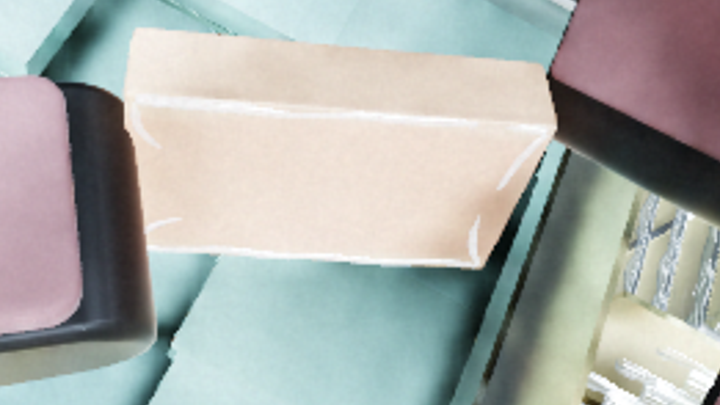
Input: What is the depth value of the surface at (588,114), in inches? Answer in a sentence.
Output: The distance between the lens and the surface at (588,114) is 3.7 inches.
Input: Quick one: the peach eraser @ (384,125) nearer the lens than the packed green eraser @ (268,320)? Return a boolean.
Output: True
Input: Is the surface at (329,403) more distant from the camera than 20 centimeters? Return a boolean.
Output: False
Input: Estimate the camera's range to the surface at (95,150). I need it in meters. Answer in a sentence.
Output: From the viewpoint of this photo, the surface at (95,150) is 0.084 meters away.
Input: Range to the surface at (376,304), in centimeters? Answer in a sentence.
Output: From the lens, the surface at (376,304) is about 14.7 centimeters away.
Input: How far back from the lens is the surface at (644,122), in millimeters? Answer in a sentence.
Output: The surface at (644,122) is at a depth of 89 millimeters.
